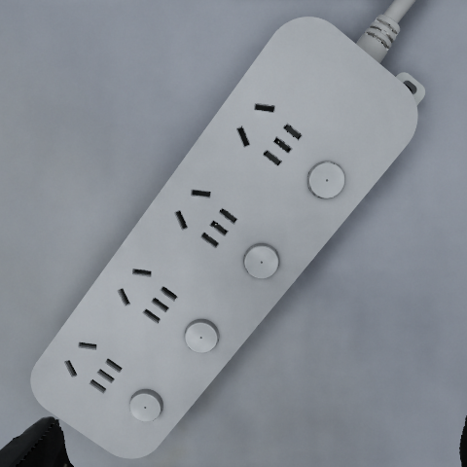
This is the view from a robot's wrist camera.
The distance separating the white power cord from the fingertips is 6.3 inches.
Moving straight along its axis, the tool tip reaches the level of the white power strip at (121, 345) after 2.9 inches.
The lateral offset of the white power strip from the gripper fingertips is 2.4 inches to the left.
Lining the jaws up with the spot at (279, 33) requires a translation of 0.3 inches to the right and 3.2 inches up.
The gripper's remaining advance to be level with the spot at (279, 33) is 4.2 inches.
The arm brings its fingertips to the spot at (17, 50) by translating the gripper 4.4 inches to the left, 3.0 inches up and 5.5 inches forward.
